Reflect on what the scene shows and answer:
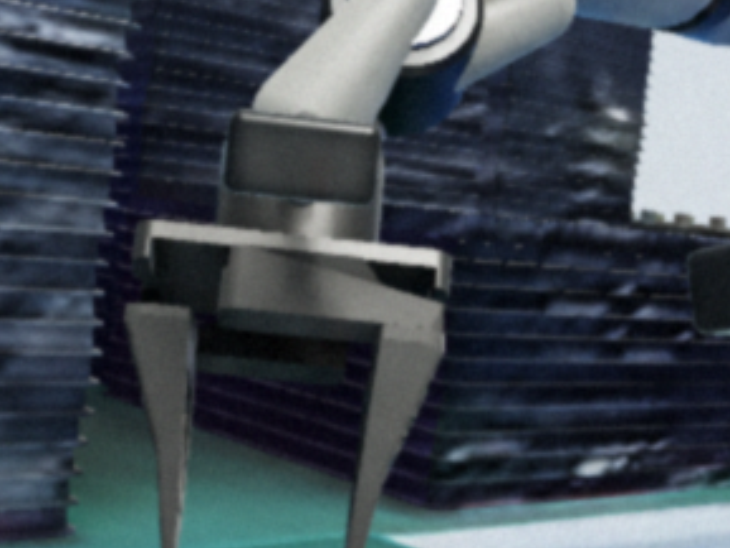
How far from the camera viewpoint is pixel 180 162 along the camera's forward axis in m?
1.22

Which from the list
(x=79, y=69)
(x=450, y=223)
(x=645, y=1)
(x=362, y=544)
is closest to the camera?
(x=362, y=544)

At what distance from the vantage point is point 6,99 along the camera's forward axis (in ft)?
2.19

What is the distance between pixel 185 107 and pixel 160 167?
57 mm

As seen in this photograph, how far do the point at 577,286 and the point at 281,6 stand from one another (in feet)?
1.56

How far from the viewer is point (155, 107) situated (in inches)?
47.29

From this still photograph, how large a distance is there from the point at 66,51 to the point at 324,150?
34.3cm

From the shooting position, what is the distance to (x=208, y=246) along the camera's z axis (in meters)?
0.46

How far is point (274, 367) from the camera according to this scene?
494 millimetres

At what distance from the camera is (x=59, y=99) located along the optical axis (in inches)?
27.18

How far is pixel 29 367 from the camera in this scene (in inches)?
27.28

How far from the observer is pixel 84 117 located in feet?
2.30

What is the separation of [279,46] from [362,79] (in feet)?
2.67

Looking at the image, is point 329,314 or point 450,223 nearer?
point 329,314

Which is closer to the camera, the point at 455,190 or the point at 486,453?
the point at 486,453

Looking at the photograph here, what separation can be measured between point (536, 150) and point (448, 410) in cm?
72.5

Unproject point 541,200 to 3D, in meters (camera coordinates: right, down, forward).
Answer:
(0.192, -0.080, 1.552)

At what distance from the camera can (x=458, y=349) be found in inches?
34.03

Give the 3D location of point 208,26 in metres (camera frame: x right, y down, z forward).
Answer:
(-0.135, -0.213, 1.222)

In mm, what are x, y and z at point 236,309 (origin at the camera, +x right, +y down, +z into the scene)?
(-40, 11, 444)

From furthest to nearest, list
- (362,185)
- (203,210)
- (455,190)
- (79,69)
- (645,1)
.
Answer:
(455,190), (203,210), (79,69), (645,1), (362,185)

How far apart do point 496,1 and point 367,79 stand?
0.223 ft

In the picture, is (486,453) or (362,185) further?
(486,453)
